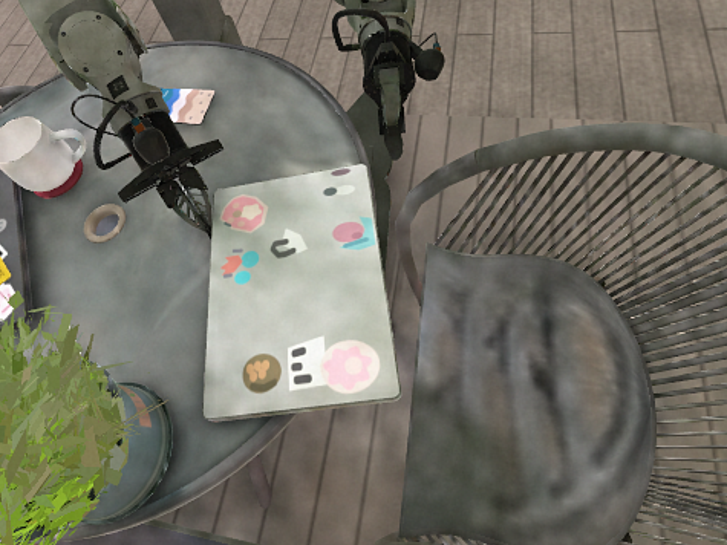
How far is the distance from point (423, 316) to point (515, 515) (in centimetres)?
34.0

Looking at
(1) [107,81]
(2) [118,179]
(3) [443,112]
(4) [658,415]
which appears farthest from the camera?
(3) [443,112]

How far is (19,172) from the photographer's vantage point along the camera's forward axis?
0.611 metres

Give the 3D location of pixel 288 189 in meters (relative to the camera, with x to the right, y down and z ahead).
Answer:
(-0.107, -0.117, 0.606)

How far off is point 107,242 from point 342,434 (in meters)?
0.785

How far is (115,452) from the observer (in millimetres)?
364

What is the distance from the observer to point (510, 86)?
161.7 centimetres

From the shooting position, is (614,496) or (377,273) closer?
(377,273)

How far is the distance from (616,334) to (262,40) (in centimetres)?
179.1

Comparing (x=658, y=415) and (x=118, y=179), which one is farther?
(x=658, y=415)

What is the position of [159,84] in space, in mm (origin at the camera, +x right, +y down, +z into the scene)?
(-367, -337, 760)

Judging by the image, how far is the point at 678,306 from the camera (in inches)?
28.78

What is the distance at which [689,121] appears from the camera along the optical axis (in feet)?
4.827

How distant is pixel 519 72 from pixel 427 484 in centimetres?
146.7

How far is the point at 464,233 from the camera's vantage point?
1389 mm

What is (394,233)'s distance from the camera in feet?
4.643

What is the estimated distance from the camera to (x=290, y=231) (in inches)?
22.71
